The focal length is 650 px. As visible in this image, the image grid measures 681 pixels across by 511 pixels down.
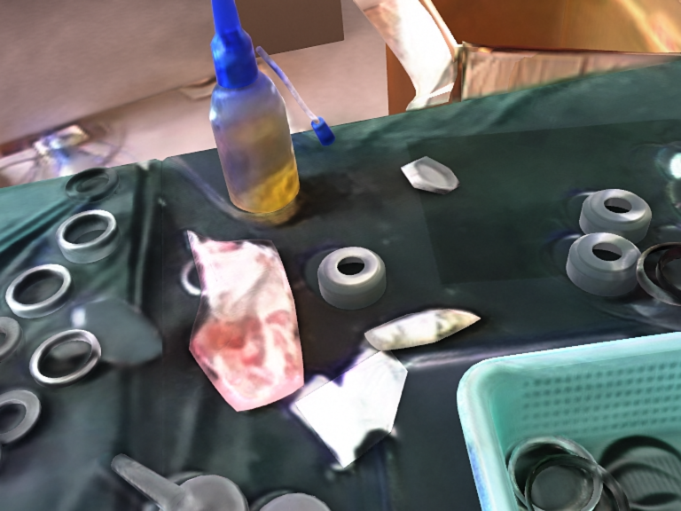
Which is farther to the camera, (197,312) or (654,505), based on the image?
(197,312)

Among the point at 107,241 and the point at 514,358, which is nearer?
the point at 514,358

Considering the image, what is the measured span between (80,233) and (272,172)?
244mm

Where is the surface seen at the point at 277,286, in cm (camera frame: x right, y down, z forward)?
(-6.4, 3.2, 66.1)

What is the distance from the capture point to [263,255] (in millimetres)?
695

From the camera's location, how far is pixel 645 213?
0.668 meters

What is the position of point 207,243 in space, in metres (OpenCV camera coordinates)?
(-0.149, -0.013, 0.725)

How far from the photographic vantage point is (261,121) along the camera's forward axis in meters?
0.678

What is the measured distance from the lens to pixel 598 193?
692 mm

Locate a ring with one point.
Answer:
(602, 475)

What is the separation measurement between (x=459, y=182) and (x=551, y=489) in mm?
386

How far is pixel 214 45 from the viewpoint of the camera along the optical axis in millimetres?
643

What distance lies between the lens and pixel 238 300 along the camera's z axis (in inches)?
25.50

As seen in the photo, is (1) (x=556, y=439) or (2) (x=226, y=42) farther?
(2) (x=226, y=42)

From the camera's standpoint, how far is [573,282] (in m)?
0.640

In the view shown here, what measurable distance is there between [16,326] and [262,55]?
1.213 feet

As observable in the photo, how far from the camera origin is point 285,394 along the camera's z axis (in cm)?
57.2

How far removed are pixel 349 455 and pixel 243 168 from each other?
1.112ft

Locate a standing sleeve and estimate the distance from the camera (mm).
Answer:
(623, 282), 611 mm
